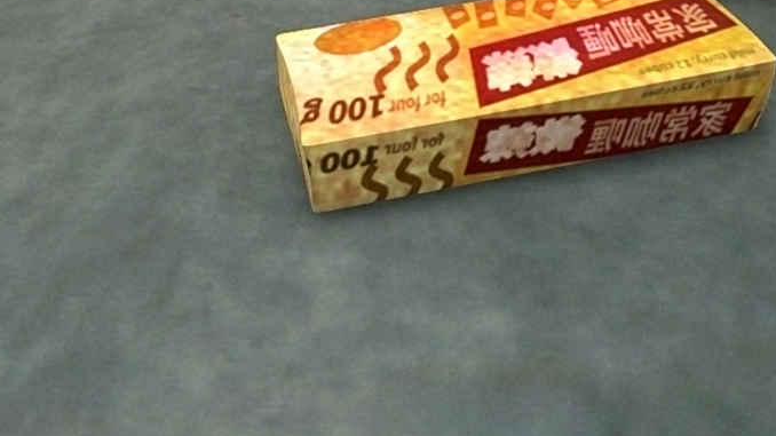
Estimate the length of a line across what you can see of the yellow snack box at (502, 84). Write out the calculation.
Physical size ≈ 15.3 cm
Edges: (289, 125), (755, 36)
Size in the image = √((755 - 289)² + (125 - 36)²) = 474 px
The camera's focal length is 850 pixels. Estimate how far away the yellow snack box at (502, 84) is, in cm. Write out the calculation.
Depth = focal length · physical size / size in the image = 850 · 15.3 / 474 = 27.4 cm
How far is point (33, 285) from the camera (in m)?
0.26
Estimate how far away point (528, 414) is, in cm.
21.0
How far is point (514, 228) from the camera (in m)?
0.26
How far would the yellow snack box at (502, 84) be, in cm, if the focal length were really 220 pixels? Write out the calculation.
Depth = focal length · physical size / size in the image = 220 · 15.3 / 474 = 7.1 cm
